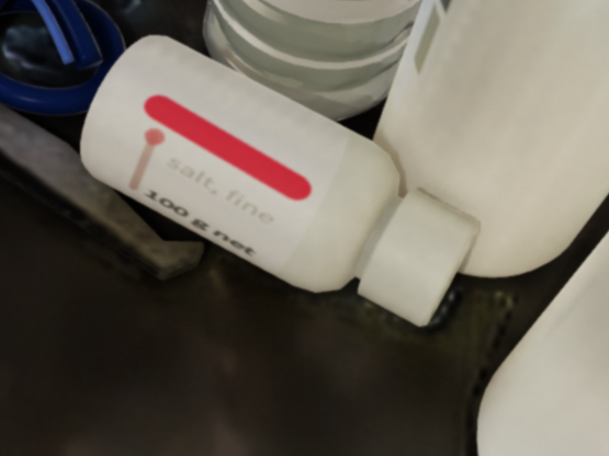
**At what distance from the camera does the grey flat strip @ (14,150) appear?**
0.293 m

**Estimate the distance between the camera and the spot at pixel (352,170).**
0.259 m

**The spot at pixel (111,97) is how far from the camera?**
0.266 m

